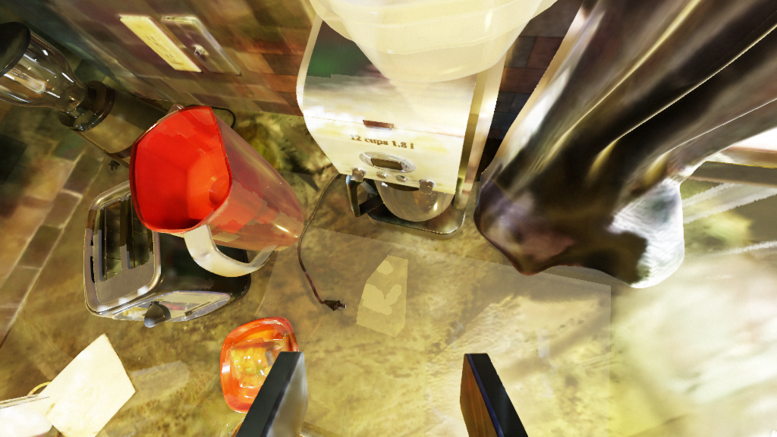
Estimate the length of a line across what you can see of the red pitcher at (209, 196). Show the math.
Real size: about 18.7 cm
Endpoints: (173, 235), (255, 149)
Apparent size = sqrt((255 - 173)^2 + (235 - 149)^2) = 119 px
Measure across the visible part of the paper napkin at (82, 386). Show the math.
Real size: about 14.1 cm
Endpoints: (63, 368), (112, 416)
Apparent size = sqrt((112 - 63)^2 + (416 - 368)^2) = 69 px
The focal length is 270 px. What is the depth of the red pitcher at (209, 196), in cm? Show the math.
Distance = focal length * real size / apparent size = 270 * 18.7 / 119 = 42.4 cm
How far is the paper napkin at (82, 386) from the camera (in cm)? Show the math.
Distance = focal length * real size / apparent size = 270 * 14.1 / 69 = 55.2 cm
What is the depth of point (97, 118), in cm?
58.5
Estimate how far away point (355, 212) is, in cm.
47.3
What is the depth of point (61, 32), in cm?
60.1
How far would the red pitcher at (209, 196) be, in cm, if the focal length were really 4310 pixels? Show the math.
Distance = focal length * real size / apparent size = 4310 * 18.7 / 119 = 677.3 cm
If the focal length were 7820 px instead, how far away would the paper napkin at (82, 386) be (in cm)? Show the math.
Distance = focal length * real size / apparent size = 7820 * 14.1 / 69 = 1598.0 cm
